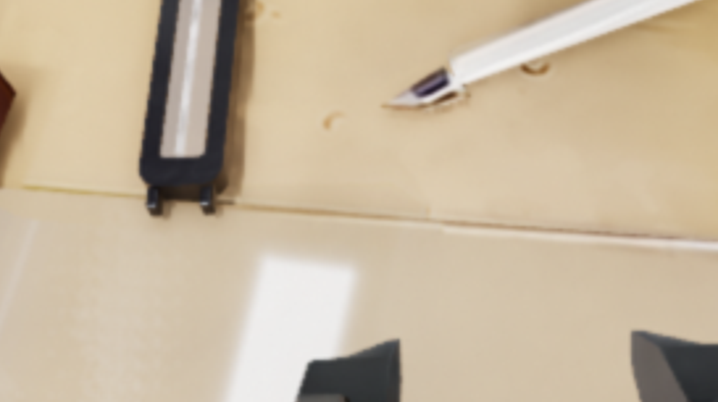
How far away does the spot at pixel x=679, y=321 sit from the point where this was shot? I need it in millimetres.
456 mm.
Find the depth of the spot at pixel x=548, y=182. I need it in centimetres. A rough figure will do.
Estimated at 49 cm.
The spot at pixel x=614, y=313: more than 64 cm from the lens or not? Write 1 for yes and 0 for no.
0
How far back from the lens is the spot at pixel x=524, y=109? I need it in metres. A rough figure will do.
Roughly 0.51 m from the viewpoint.
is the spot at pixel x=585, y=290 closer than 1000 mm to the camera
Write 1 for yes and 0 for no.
1
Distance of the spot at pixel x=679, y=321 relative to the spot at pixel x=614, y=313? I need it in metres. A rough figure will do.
Straight line: 0.02 m.
